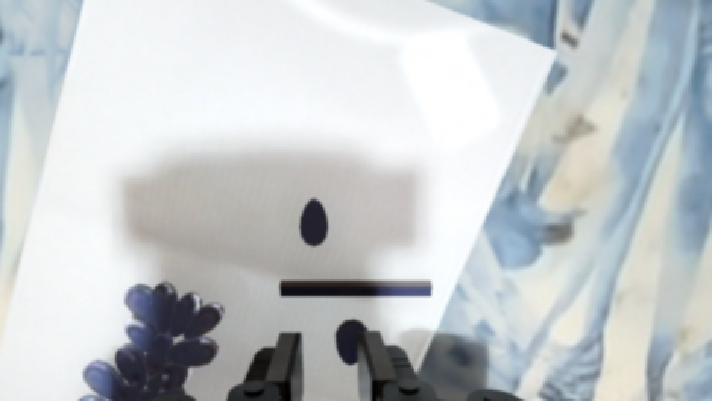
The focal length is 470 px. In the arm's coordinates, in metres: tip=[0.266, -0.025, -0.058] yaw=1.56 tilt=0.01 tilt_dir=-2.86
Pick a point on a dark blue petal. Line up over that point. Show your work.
Dark blue petal: pixel (313, 217)
Where the gripper would land: (329, 342)
Error right in the picture ≈ -0.005 m
Error up in the picture ≈ 0.046 m
Picture right, in the arm's axes = (cos(yaw), sin(yaw)) = (cos(1.56), sin(1.56)) = (0.011, 1.000)
Picture up, in the arm's axes = (-sin(yaw), cos(yaw)) = (-1.000, 0.011)
Move = error right × picture right + error up × picture up = -0.005 × (0.011, 1.000) + 0.046 × (-1.000, 0.011) = (-0.046, -0.004) m
Goal = tip + move = (0.266, -0.025) + (-0.046, -0.004) = (0.220, -0.029) m
Length of the move = √((-0.046)² + (-0.004)²) = 0.046 m
Lined up to begin with (within 0.02 m)? 0.046 ≥ 0.02, so no
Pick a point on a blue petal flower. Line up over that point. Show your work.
Blue petal flower: pixel (154, 337)
Where the gripper would land: (329, 342)
Error right in the picture ≈ -0.062 m
Error up in the picture ≈ 0.004 m
Picture right, in the arm's axes = (cos(yaw), sin(yaw)) = (cos(1.56), sin(1.56)) = (0.011, 1.000)
Picture up, in the arm's axes = (-sin(yaw), cos(yaw)) = (-1.000, 0.011)
Move = error right × picture right + error up × picture up = -0.062 × (0.011, 1.000) + 0.004 × (-1.000, 0.011) = (-0.005, -0.062) m
Goal = tip + move = (0.266, -0.025) + (-0.005, -0.062) = (0.261, -0.087) m
Length of the move = √((-0.005)² + (-0.062)²) = 0.062 m
Lined up to begin with (within 0.02 m)? 0.062 ≥ 0.02, so no
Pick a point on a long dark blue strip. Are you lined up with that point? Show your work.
Long dark blue strip: pixel (308, 286)
Where the gripper would land: (329, 342)
Error right in the picture ≈ -0.007 m
Error up in the picture ≈ 0.022 m
Picture right, in the arm's axes = (cos(yaw), sin(yaw)) = (cos(1.56), sin(1.56)) = (0.011, 1.000)
Picture up, in the arm's axes = (-sin(yaw), cos(yaw)) = (-1.000, 0.011)
Move = error right × picture right + error up × picture up = -0.007 × (0.011, 1.000) + 0.022 × (-1.000, 0.011) = (-0.022, -0.007) m
Goal = tip + move = (0.266, -0.025) + (-0.022, -0.007) = (0.244, -0.032) m
Length of the move = √((-0.022)² + (-0.007)²) = 0.023 m
Lined up (within 0.02 m)? 0.023 ≥ 0.02, so no
